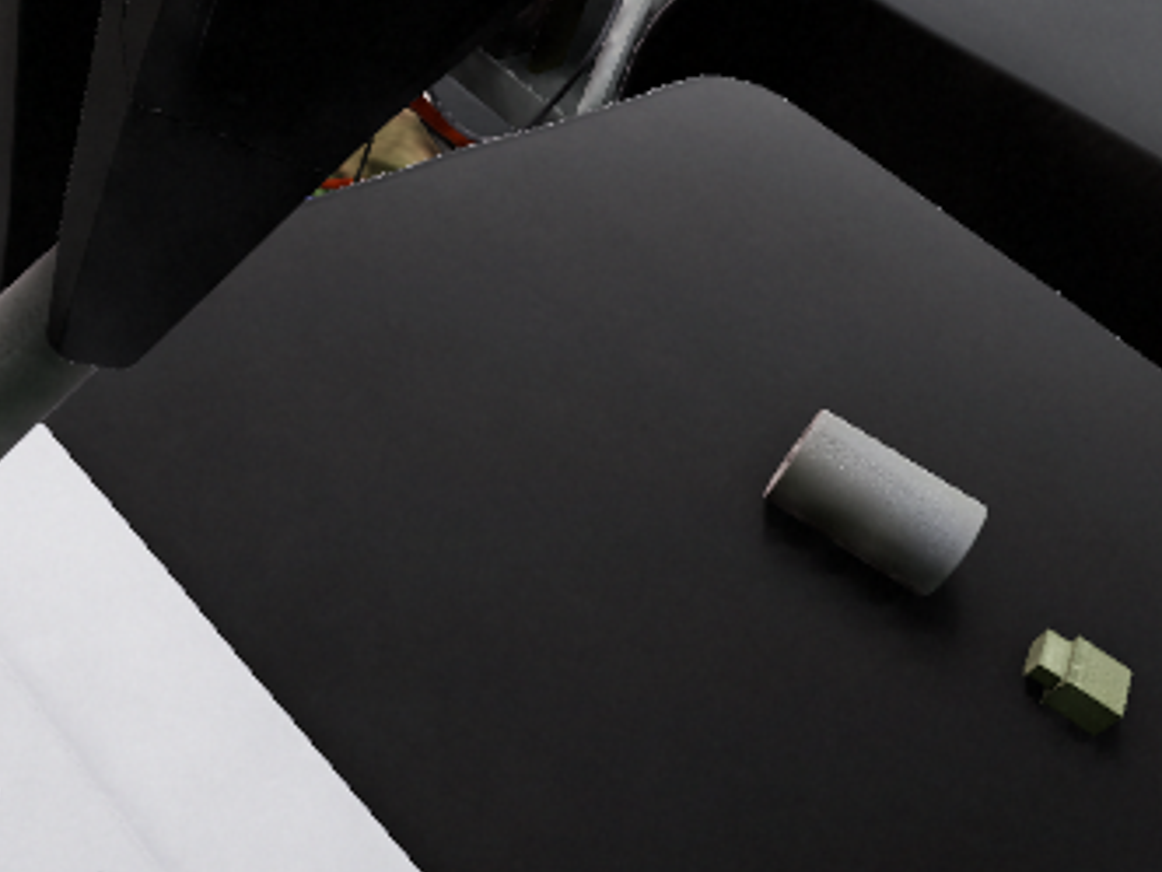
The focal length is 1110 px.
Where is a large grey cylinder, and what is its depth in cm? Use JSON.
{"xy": [908, 527], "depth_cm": 33.6}
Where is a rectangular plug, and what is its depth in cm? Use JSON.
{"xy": [1058, 663], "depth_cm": 33.7}
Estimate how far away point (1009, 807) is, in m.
0.311
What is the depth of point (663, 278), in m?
0.432
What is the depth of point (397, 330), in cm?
37.2
